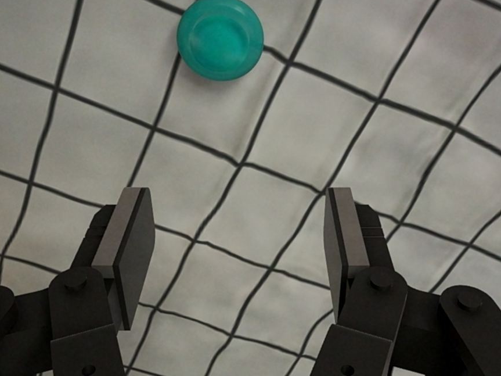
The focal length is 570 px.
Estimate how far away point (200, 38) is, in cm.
19.6
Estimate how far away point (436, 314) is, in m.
0.128
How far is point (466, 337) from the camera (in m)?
0.116
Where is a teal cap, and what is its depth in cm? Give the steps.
Pixel: (216, 49)
Edge pixels: (176, 38), (263, 38)
Size in the image = 263 − 176 = 87 px
Physical size ≈ 3.0 cm
Distance = focal length × physical size / size in the image = 570 × 3.0 / 87 = 19.7 cm
